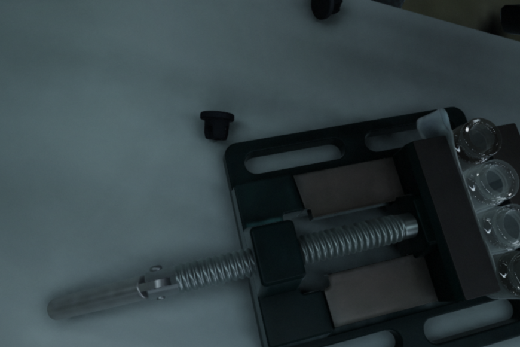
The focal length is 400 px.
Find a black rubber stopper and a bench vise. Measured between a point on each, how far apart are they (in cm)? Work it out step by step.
Black rubber stopper: pixel (212, 123), depth ~ 21.6 cm
Bench vise: pixel (400, 176), depth ~ 20.6 cm
Difference in the image plane ~ 10.3 cm
Depth difference = 21.6 - 20.6 = 1.0 cm
Distance = sqrt(difference in the image plane**2 + depth difference**2) = sqrt(10.3**2 + 1.0**2) = 10.3 cm
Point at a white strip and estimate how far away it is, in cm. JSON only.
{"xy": [436, 128], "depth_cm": 20.2}
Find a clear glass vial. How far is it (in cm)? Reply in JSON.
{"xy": [501, 182], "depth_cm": 19.5}
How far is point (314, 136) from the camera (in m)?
0.227
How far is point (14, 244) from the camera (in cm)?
20.0
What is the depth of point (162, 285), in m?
0.168
